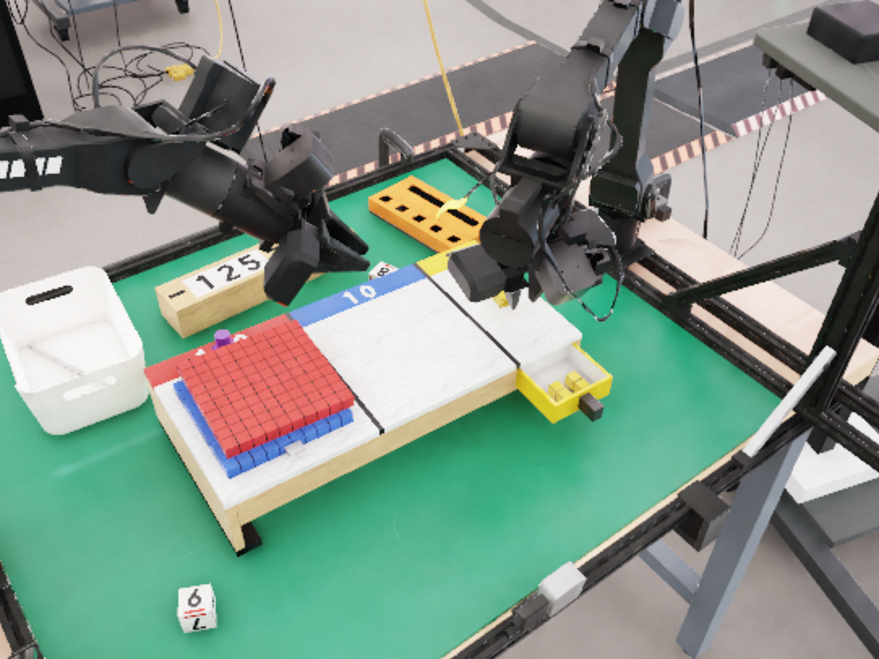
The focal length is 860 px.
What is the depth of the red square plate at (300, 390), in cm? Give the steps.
Physical size ≈ 14.1 cm
Edge pixels: (201, 411), (325, 359)
Apparent size = √((325 - 201)² + (411 - 359)²) = 134 px
Distance = focal length · physical size / apparent size = 860 · 14.1 / 134 = 90.5 cm
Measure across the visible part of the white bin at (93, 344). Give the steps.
Physical size ≈ 14.7 cm
Edge pixels: (12, 370), (134, 327)
Apparent size = √((134 - 12)² + (370 - 327)²) = 129 px
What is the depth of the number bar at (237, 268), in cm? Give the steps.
Physical size ≈ 10.9 cm
Edge pixels: (190, 289), (264, 257)
Apparent size = √((264 - 190)² + (289 - 257)²) = 81 px
Distance = focal length · physical size / apparent size = 860 · 10.9 / 81 = 115.7 cm
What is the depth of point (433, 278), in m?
1.087
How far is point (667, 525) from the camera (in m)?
0.943
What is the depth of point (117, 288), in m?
1.195
